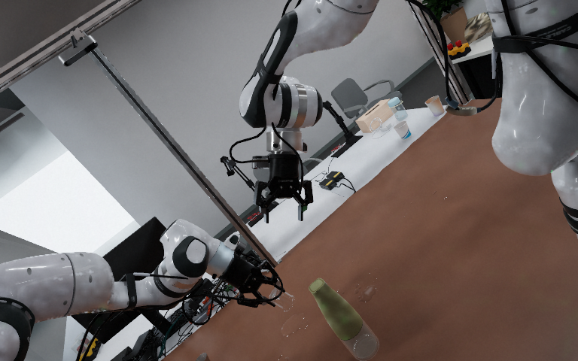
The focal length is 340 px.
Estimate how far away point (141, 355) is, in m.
1.465
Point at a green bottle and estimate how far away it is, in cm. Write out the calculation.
Position in the image: (357, 331)
Endpoints: (313, 282), (373, 356)
Size in pixels = √((373 - 313)² + (356 - 282)²) = 95 px
Actual size ≈ 23.2 cm
Depth = focal length × actual size / size in pixels = 340 × 23.2 / 95 = 83.0 cm
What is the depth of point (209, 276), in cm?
186.2
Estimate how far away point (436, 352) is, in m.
0.724
